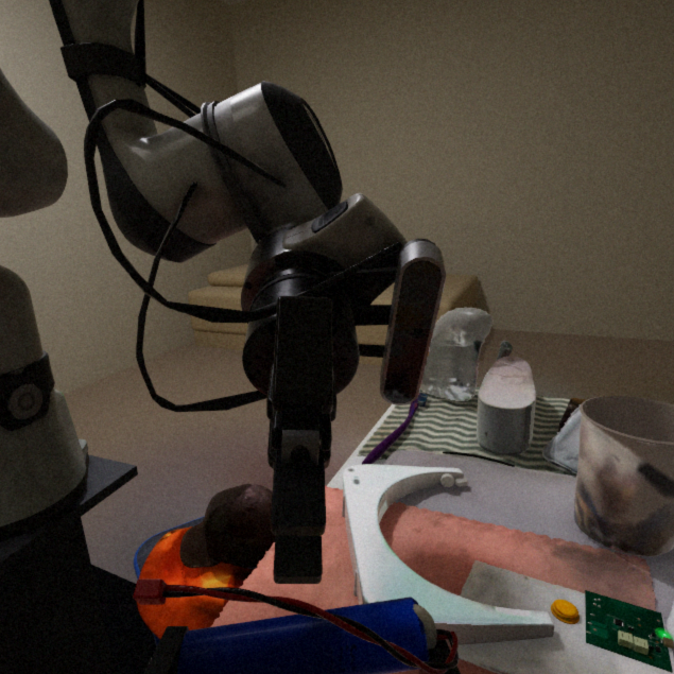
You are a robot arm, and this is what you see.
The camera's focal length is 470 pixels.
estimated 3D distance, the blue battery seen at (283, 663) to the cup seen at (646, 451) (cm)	34.8
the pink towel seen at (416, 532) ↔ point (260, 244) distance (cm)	29.6
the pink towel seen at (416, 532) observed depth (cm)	43.9
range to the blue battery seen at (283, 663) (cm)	13.6
